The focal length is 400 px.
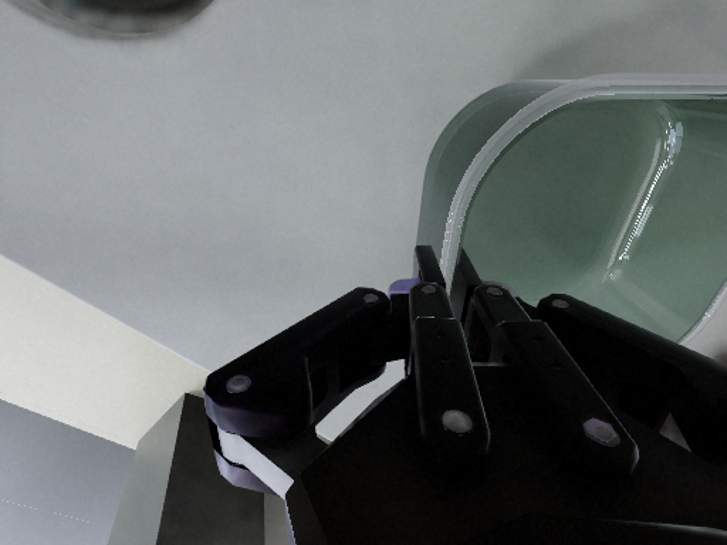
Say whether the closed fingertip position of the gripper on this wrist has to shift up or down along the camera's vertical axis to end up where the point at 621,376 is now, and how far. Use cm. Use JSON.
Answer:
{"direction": "down", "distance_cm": 3.0}

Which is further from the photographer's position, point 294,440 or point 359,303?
point 359,303

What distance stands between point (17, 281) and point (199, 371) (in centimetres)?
59.1

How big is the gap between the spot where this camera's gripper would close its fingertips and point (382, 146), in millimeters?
65

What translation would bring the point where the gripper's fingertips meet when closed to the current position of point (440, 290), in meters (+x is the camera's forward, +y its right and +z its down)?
(-0.046, -0.007, 0.008)

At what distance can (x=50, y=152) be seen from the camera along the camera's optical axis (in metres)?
0.166

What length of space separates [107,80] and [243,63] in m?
0.052

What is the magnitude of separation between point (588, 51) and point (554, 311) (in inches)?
5.48

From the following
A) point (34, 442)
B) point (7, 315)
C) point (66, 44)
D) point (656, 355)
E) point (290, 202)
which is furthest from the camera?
point (34, 442)

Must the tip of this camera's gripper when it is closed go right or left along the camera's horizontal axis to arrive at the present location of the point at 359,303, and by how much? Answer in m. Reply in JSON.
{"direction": "left", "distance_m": 0.032}

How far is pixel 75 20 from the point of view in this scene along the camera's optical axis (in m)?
0.154

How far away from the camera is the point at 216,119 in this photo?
0.171 meters

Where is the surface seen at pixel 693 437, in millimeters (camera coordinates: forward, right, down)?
(85, 70, 35)

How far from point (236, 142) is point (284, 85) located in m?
0.032

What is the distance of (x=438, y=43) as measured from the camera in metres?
0.170

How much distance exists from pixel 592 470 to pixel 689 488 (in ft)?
0.058

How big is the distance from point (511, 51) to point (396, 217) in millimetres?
91

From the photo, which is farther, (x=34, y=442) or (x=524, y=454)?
(x=34, y=442)

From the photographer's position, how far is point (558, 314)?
0.115m

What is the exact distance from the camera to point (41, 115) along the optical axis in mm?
158

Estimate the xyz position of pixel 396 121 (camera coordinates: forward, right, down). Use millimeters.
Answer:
(185, 15, -70)

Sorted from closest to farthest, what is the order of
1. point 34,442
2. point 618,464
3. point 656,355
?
point 618,464 → point 656,355 → point 34,442

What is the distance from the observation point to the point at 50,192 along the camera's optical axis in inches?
6.89

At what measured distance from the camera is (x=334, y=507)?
0.211 ft

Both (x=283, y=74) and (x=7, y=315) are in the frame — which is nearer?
(x=283, y=74)

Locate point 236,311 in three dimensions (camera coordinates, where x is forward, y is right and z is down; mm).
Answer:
(232, -73, 23)

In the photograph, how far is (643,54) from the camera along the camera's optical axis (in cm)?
18.9
